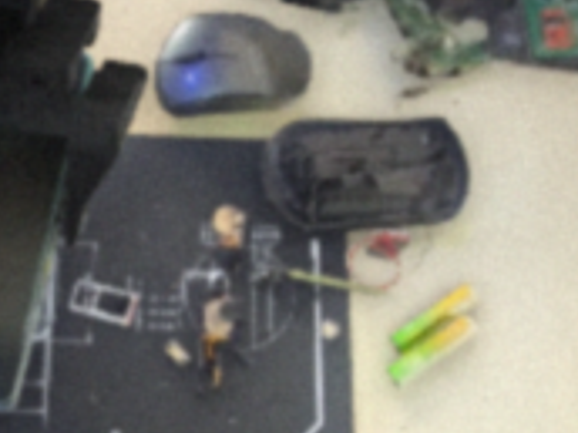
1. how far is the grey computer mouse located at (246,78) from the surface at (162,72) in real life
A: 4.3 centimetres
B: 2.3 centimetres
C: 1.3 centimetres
A: 4.3 centimetres
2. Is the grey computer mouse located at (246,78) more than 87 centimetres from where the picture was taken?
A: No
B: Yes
A: No
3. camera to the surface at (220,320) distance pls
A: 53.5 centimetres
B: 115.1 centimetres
A: 53.5 centimetres
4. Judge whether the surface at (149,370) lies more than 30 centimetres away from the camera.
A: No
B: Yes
B: Yes
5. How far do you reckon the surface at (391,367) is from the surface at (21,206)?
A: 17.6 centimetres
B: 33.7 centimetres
A: 17.6 centimetres
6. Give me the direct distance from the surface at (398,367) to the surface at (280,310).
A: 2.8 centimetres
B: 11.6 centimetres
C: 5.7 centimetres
C: 5.7 centimetres
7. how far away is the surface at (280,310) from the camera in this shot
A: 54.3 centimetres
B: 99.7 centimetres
A: 54.3 centimetres
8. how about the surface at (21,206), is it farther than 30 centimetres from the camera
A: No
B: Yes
B: Yes
